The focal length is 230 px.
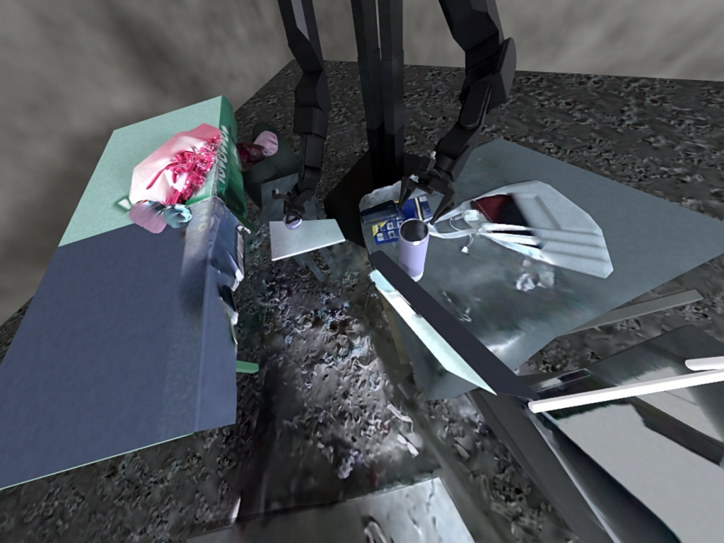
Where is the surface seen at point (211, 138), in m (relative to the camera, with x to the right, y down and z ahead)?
(-0.575, -0.507, 0.875)

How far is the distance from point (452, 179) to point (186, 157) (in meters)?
0.838

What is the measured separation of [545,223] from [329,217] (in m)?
0.991

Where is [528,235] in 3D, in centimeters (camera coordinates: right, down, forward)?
(48.3, -10.6, 66.6)

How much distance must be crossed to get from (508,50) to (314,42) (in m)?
0.544

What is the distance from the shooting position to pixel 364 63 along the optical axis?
0.795 metres

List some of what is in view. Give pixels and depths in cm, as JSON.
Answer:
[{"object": "lavender water bottle", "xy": [410, 230], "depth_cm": 55.5}, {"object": "white drawstring bag", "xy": [577, 241], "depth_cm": 63.5}, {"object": "teal rag", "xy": [172, 215], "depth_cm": 66.5}, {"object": "white rectangular slab", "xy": [285, 247], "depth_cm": 99.6}]

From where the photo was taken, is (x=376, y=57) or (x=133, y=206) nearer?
(x=133, y=206)

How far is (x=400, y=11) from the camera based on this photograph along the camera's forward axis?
0.678 meters

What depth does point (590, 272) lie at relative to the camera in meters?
0.601

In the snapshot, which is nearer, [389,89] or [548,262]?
[548,262]

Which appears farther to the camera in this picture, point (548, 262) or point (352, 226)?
point (352, 226)

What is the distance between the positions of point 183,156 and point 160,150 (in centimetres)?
11.4

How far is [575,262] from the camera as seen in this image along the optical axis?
2.000ft

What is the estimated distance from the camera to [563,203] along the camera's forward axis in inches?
27.20

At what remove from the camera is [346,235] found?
140.0cm

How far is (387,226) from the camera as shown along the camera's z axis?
0.774 metres

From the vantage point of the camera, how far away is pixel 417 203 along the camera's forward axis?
799 millimetres
